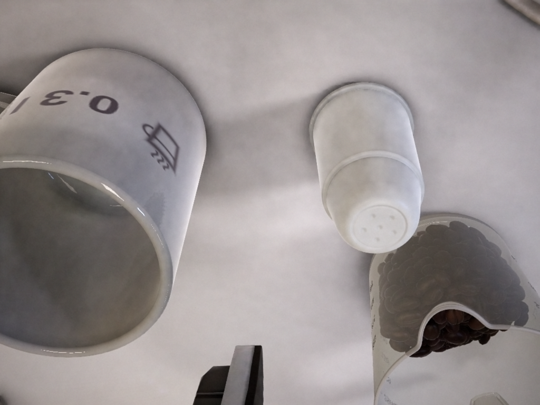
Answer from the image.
Operator: For the hand to aim right at the white container at x=363, y=127, up or down according to its camera? Answer in a sentence.
Robot: The gripper should go up.
Operator: Where does the surface at x=52, y=387 sit relative to the end effector, in its frame, along all three axes? Reply in plain English.
Robot: To get to the surface at x=52, y=387: 18.0 centimeters to the left, 11.5 centimeters down and 18.1 centimeters forward.
Operator: Along the hand's up/down axis, how far is the surface at x=283, y=362 from the gripper's pointing line? Answer in a sentence.
Robot: You need 9.2 centimeters down.
Operator: Tell me if the tool tip is pointed at the coffee bean at x=451, y=338 with no more than 3 centimeters of miss. Write 1 for yes and 0 for no.
Robot: 0
Operator: Quick one: lateral offset from the jaws to the surface at x=283, y=362? Tell me briefly.
Robot: Looks like 4.1 centimeters to the left.
Operator: What forward advance puts the fingertips level with the white container at x=363, y=127? Tell me briefly.
Robot: About 8.3 centimeters along the axis.
Operator: How much further along its pointing direction must the tool tip go to reach the level of the coffee bean at x=451, y=338? Tell me briefly.
Robot: 11.3 centimeters in the pointing direction.
